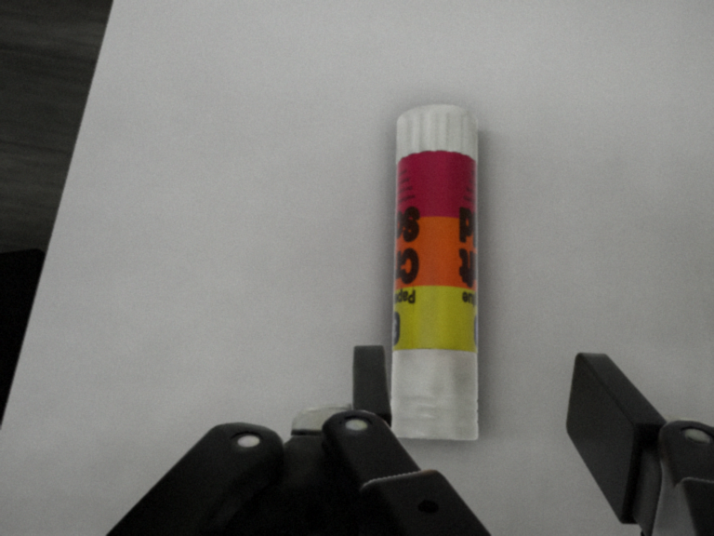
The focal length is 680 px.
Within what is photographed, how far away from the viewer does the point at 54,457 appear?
234mm

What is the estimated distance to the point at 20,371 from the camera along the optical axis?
240mm

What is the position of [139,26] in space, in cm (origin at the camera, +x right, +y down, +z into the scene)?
(-8.7, -9.6, 27.0)

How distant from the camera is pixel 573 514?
9.42 inches

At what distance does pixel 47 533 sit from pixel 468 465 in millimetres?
146

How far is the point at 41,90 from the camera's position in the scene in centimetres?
117.0

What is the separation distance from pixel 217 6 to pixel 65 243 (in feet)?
0.367

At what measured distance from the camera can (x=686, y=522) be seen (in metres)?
0.093

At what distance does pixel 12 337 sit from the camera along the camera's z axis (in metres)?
0.991

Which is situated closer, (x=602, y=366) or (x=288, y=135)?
(x=602, y=366)

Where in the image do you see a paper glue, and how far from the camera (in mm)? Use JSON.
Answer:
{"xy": [420, 281], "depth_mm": 226}

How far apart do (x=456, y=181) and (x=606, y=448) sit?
11.4 cm

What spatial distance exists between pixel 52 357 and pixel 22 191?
3.312 feet

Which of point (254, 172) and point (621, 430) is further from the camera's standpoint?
point (254, 172)

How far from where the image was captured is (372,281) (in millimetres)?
253

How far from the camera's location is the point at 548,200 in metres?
0.264

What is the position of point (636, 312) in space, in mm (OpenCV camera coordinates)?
(106, 17, 256)

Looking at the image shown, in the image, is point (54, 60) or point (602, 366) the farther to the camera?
point (54, 60)
